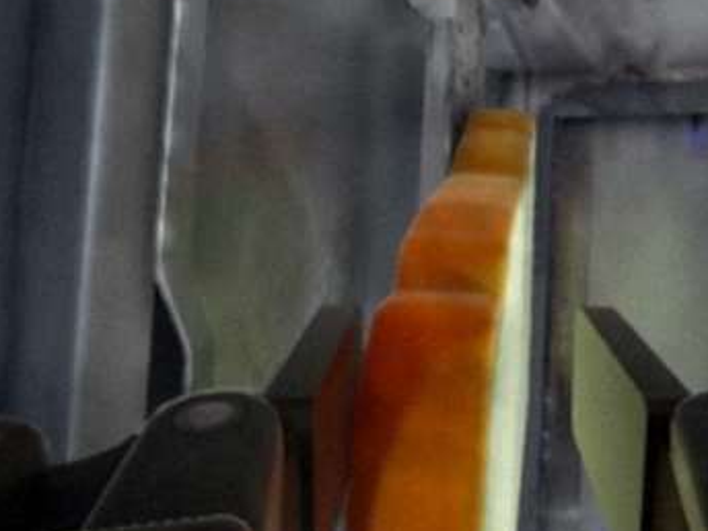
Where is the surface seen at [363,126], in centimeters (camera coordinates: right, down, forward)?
(0.5, -4.4, 18.9)

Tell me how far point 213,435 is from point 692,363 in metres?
0.252

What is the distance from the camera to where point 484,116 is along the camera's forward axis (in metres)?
0.182

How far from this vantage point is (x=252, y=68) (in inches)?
5.78

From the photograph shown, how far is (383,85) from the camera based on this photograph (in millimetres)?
197

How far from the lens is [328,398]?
77 mm

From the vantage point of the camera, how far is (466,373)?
0.091 meters

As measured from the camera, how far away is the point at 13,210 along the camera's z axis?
107 mm

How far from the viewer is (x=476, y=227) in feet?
0.383

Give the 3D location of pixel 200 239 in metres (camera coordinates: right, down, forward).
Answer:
(-0.030, -0.007, 0.140)

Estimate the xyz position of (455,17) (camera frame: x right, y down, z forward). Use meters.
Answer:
(0.032, -0.075, 0.177)

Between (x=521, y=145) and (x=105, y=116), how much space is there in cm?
10.6

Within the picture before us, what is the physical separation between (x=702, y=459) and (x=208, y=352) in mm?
80

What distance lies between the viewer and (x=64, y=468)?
6.5cm

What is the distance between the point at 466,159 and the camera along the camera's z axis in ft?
0.533
